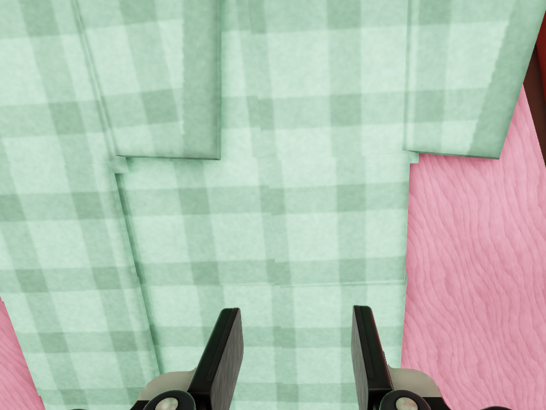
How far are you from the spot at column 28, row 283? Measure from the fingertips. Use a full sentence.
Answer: The distance from the fingertips to the spot at column 28, row 283 is 0.155 meters.
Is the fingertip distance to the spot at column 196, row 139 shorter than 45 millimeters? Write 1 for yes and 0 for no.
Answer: 0
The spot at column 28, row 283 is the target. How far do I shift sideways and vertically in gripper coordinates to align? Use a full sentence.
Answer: The in-plane displacement from the gripper axis to the spot at column 28, row 283 amounts to 0.145 meters to the left and 0.014 meters down.
